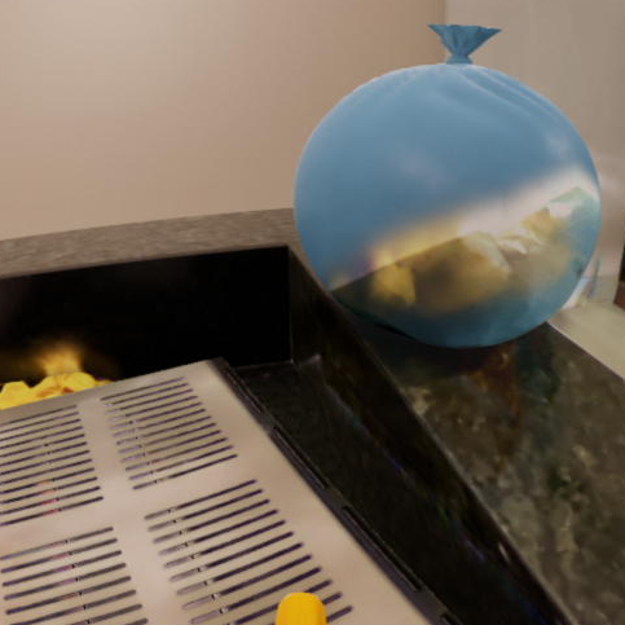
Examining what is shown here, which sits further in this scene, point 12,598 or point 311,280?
point 311,280

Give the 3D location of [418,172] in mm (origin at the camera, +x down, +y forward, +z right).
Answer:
(-103, 379, 78)

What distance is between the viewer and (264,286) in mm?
785

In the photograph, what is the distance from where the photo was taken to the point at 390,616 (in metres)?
0.18

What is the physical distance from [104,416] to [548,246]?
1.097ft

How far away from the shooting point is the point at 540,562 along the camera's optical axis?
0.867ft

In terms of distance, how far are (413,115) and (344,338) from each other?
25.1 cm

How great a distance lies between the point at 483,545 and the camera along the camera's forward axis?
31.6cm

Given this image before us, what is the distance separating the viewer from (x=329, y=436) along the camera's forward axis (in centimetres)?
67.5

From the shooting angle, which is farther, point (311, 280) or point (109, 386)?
point (311, 280)

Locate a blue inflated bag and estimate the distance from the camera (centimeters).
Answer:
(399, 188), 38.6 centimeters

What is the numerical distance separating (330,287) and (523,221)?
18.6cm

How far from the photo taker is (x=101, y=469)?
253mm

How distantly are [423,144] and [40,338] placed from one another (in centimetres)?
61.5

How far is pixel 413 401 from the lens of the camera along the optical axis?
41.5cm

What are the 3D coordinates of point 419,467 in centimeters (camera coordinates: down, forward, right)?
(12.3, 40.6, 8.5)

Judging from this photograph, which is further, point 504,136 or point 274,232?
point 274,232

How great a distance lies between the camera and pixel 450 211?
37.4 cm
